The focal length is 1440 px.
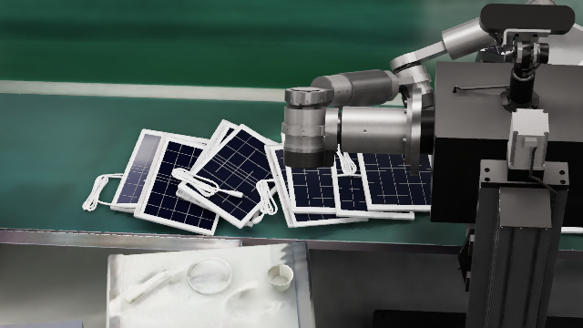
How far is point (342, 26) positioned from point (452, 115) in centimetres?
90.1

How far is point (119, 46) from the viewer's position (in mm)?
3284

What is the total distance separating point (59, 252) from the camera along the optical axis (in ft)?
9.538

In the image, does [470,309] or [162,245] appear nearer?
[470,309]

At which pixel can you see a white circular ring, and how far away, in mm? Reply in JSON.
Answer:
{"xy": [216, 273], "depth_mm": 2639}

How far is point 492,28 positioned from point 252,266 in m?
0.644

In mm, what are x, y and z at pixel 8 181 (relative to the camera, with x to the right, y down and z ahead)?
(-595, 37, 3028)

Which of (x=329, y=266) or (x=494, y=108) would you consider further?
(x=329, y=266)

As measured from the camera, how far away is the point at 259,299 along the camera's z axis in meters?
2.603

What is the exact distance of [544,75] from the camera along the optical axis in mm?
2496

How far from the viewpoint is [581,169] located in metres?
2.446

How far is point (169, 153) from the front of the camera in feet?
9.891

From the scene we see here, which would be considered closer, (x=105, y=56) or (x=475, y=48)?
(x=475, y=48)

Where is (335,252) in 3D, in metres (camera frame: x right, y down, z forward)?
(0.116, 0.233, 3.771)

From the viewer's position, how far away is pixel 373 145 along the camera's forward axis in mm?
2514

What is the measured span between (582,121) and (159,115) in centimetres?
105.6

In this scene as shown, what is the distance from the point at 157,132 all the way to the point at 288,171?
0.323 m

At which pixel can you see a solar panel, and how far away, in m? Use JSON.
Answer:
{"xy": [178, 212], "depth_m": 2.923}

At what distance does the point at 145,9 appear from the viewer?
11.026 ft
